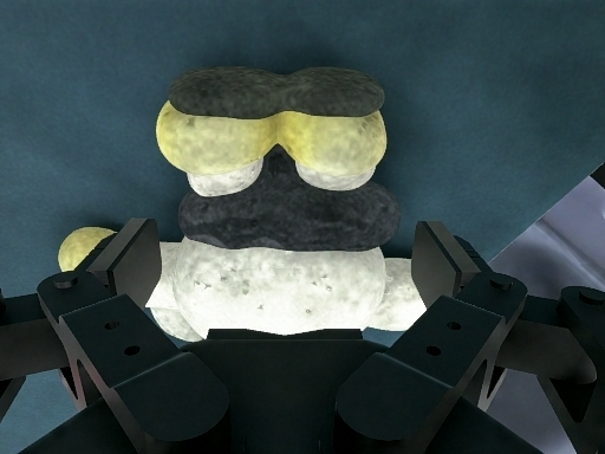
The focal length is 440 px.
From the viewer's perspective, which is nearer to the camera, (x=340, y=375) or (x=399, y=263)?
(x=340, y=375)

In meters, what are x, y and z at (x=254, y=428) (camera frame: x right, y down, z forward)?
(-0.007, 0.030, 0.066)

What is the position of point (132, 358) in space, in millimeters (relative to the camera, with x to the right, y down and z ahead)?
(-27, 21, 70)

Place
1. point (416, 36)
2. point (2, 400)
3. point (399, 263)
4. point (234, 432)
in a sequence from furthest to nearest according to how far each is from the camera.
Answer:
1. point (399, 263)
2. point (416, 36)
3. point (2, 400)
4. point (234, 432)

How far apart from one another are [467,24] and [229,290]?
0.404 feet

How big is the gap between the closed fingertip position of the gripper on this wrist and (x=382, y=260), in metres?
0.040

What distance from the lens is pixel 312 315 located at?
6.34 inches

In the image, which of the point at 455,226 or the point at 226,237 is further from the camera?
the point at 455,226

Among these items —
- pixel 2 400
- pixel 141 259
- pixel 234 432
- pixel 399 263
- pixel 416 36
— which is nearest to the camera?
pixel 234 432

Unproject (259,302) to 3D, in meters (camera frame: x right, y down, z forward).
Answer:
(-0.016, 0.027, 0.159)

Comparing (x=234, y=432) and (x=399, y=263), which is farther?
(x=399, y=263)

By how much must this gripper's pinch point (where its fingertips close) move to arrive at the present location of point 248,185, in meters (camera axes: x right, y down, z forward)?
(-0.014, -0.019, 0.005)

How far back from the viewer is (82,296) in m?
0.096

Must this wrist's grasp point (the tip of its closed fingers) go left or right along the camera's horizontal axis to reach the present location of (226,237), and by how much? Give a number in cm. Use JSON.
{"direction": "left", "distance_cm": 2.2}

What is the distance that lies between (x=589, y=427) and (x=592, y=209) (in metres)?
0.599

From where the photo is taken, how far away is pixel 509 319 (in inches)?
3.57

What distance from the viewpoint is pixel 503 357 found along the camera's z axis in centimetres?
10.4

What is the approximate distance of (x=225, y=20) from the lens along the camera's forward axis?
146mm

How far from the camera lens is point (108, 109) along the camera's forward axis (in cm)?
16.2

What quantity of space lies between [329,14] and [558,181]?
0.387ft

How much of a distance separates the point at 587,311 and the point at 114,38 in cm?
15.8

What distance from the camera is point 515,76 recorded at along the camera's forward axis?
6.23 inches

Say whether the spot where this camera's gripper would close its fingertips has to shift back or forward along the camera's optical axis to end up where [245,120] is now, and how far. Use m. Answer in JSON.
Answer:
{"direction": "back", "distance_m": 0.023}

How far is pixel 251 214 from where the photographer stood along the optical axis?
0.153m

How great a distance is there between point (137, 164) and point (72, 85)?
0.036 metres

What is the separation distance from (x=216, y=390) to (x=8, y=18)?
149 mm

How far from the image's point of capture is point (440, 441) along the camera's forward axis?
0.064 meters
